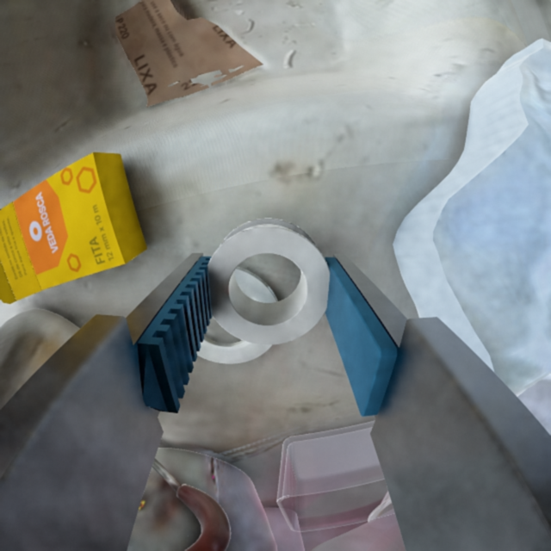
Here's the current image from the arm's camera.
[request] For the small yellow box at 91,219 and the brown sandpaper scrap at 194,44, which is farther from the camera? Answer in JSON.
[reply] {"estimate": "brown sandpaper scrap"}
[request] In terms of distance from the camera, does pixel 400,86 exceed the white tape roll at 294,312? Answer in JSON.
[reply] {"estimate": true}
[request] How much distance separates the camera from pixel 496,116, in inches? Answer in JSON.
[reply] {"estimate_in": 2.5}
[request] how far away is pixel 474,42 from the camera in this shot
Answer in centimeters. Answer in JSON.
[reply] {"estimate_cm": 8.6}
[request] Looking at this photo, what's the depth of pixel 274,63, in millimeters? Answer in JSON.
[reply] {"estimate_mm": 177}
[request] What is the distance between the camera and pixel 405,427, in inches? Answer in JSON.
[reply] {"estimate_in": 1.3}
